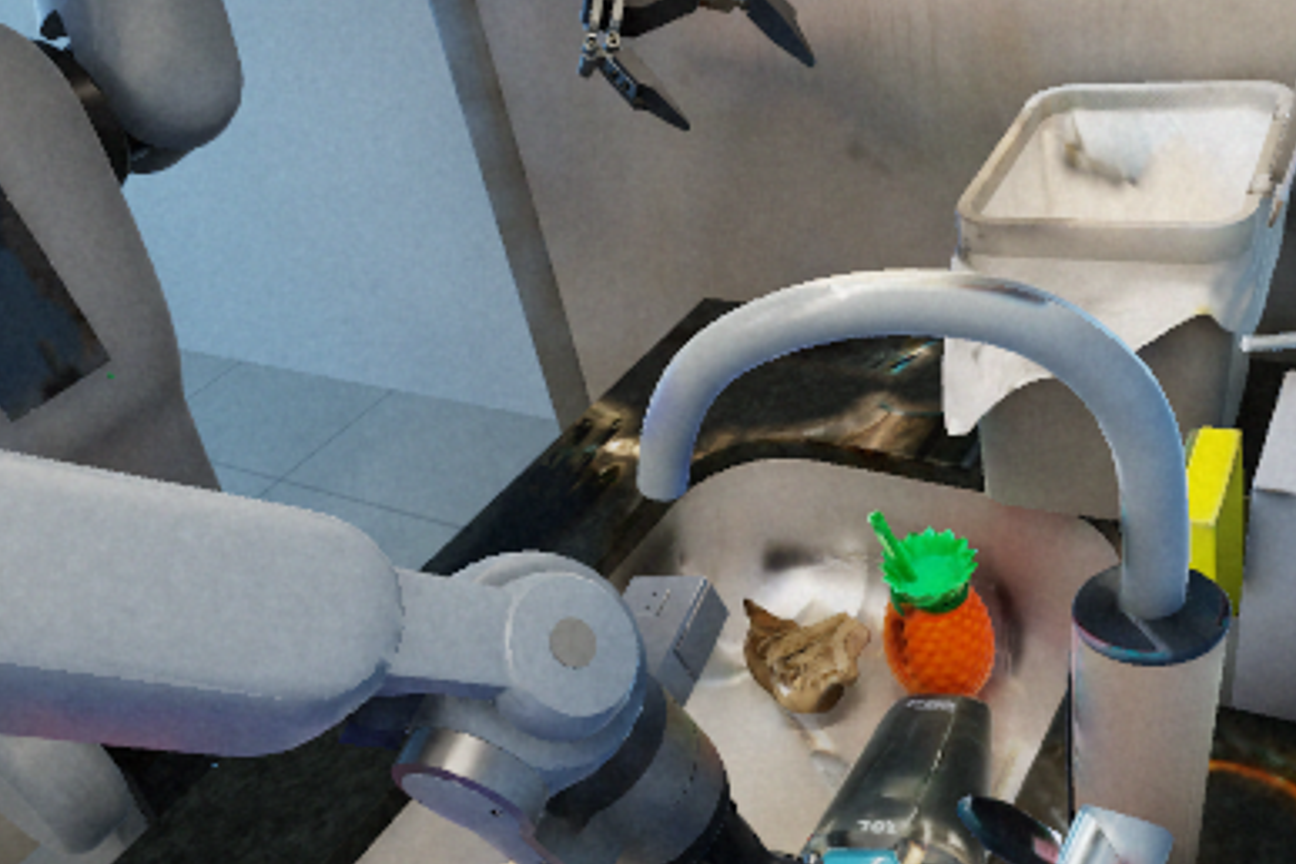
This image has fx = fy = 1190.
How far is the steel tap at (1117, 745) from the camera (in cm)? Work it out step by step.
Real span: about 5.6 cm
Opposite edges: (1065, 741), (1208, 753)
Span in pixels = sqrt((1208 - 1065)^2 + (753 - 741)^2) = 144 px
Distance from the camera = focal length * real span / span in pixels = 1190 * 5.6 / 144 = 46.3 cm
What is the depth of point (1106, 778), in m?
0.49
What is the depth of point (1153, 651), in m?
0.43
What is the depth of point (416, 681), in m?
0.41
